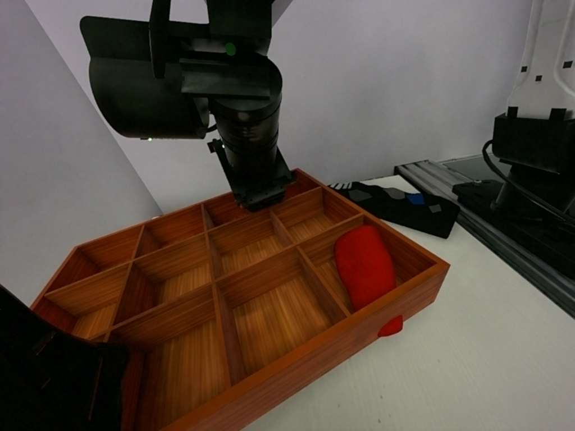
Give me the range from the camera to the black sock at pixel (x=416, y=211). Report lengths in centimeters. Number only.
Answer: 35.7
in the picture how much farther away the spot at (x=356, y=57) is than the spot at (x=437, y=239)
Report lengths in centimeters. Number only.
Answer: 11.7
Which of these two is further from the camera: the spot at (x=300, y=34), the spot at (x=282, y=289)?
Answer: spot at (x=300, y=34)
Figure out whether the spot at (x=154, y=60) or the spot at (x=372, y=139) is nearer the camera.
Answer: spot at (x=154, y=60)
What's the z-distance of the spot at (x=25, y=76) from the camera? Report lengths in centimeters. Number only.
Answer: 36.4
